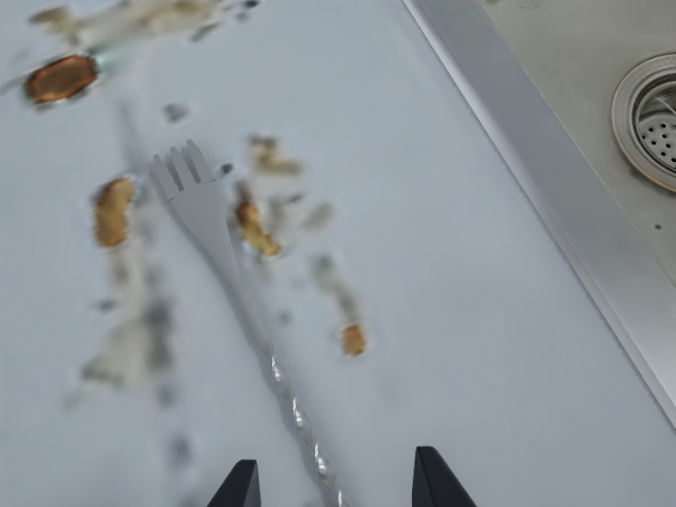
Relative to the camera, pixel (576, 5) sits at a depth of 41.5 cm.
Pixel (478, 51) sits 20.1 cm from the camera.
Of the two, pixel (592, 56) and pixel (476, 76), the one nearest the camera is pixel (476, 76).
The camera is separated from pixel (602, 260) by 17.4 cm.
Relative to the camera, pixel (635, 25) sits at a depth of 40.8 cm.
